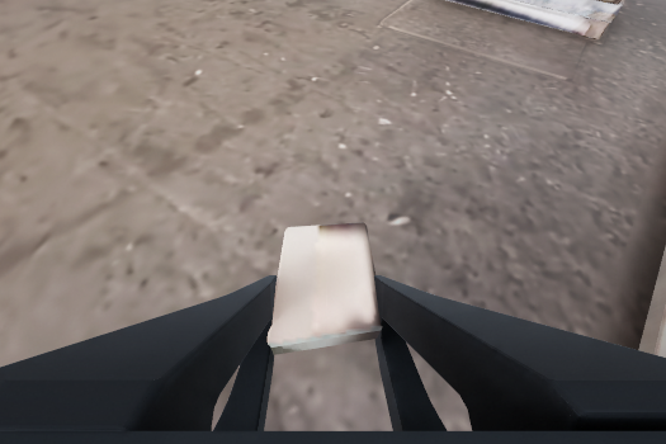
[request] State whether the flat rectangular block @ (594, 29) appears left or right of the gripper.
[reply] From what I can see, right.
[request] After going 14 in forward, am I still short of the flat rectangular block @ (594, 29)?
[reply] no
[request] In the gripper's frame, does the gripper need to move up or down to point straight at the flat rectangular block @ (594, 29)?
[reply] The gripper should go up.
